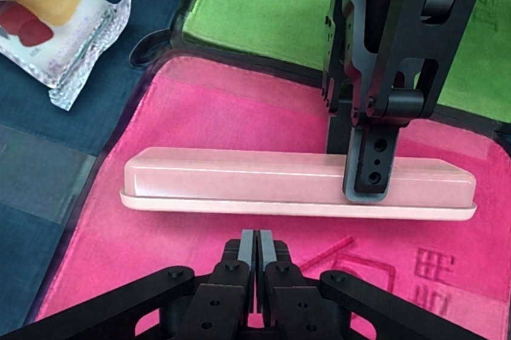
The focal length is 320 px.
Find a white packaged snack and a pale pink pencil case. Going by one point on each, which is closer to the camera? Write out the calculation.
White packaged snack: pixel (55, 21), depth: about 22.9 cm
Pale pink pencil case: pixel (143, 188), depth: about 17.0 cm
Compare the depths: 17.0 < 22.9
Answer: pale pink pencil case
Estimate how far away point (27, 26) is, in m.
0.223
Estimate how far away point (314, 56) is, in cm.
25.6
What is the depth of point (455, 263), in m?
0.220
